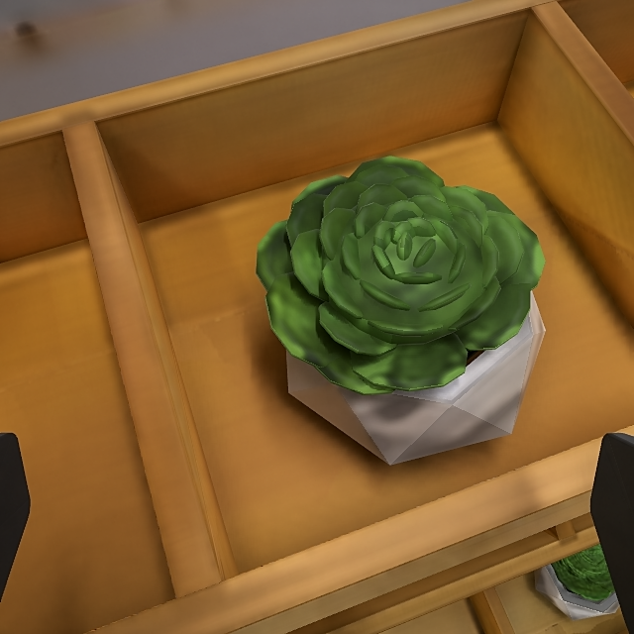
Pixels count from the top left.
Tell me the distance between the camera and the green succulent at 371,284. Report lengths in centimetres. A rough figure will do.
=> Somewhere near 14 centimetres.
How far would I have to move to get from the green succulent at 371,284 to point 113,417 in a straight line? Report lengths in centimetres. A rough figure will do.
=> ~8 centimetres
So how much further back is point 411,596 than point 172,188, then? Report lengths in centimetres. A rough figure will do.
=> by 8 centimetres
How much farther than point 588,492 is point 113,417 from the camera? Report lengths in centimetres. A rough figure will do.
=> Estimated 5 centimetres.
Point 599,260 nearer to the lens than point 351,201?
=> no
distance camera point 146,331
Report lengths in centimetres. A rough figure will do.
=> Approximately 14 centimetres.
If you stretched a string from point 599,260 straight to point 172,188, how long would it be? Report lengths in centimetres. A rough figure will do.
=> Somewhere around 13 centimetres.
